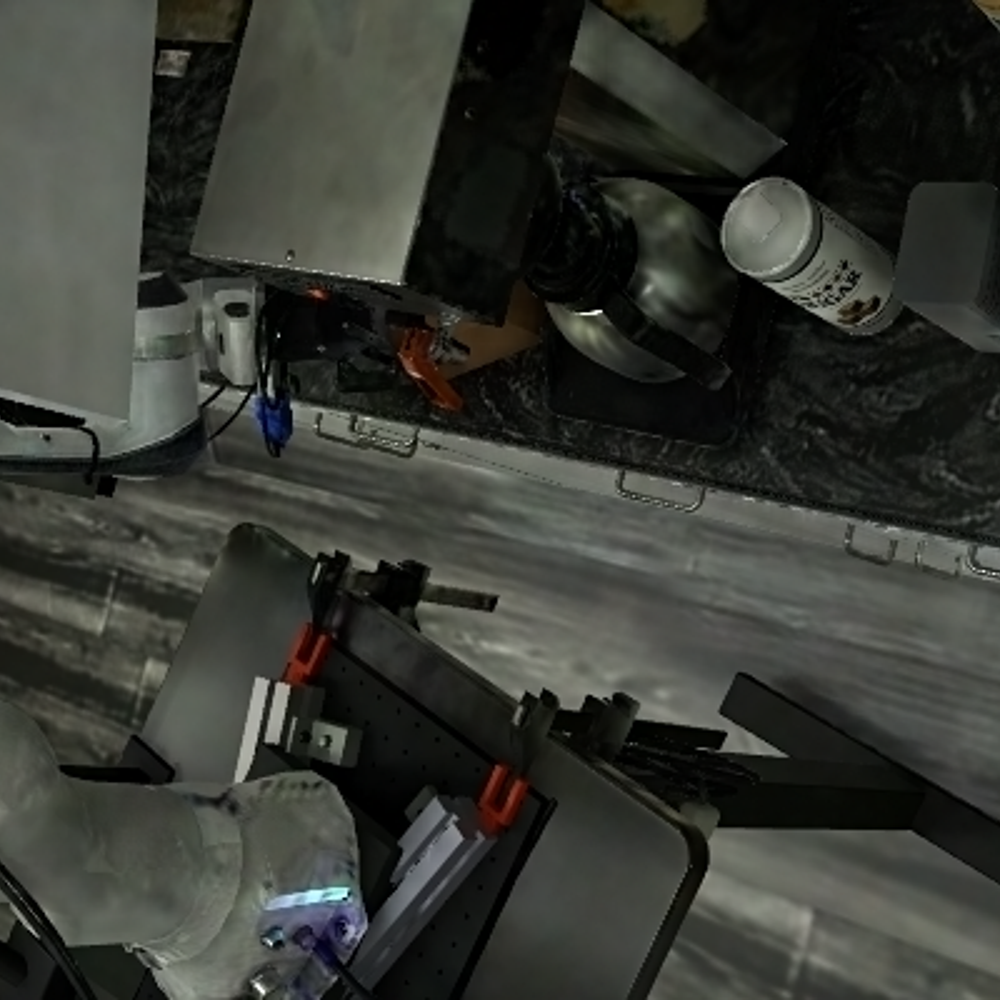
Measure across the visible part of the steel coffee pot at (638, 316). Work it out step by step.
Real span ≈ 15.8 cm
Opposite edges: (609, 367), (681, 197)
Span in the image = √((681 - 609)² + (367 - 197)²) = 185 px
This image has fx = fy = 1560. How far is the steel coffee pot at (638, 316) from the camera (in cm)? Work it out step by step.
Distance = focal length · real span / span in the image = 1560 · 15.8 / 185 = 133.2 cm
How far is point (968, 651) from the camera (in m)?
2.160
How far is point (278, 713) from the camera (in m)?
1.305
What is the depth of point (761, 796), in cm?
171.9
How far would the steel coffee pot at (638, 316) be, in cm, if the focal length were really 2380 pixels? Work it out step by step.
Distance = focal length · real span / span in the image = 2380 · 15.8 / 185 = 203.3 cm
